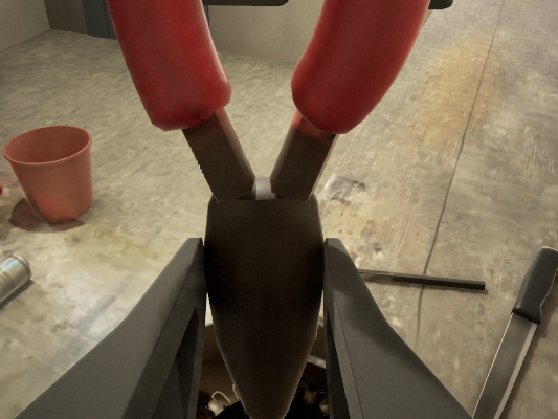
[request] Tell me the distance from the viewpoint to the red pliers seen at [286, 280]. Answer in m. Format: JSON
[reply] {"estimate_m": 0.127}
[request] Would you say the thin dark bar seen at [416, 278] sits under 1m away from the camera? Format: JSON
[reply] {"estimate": true}
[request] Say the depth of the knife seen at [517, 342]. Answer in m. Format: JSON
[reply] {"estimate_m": 0.428}
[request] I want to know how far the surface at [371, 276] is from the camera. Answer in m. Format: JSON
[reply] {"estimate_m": 0.494}
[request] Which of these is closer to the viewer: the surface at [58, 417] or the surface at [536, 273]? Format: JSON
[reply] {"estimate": "surface at [58, 417]"}
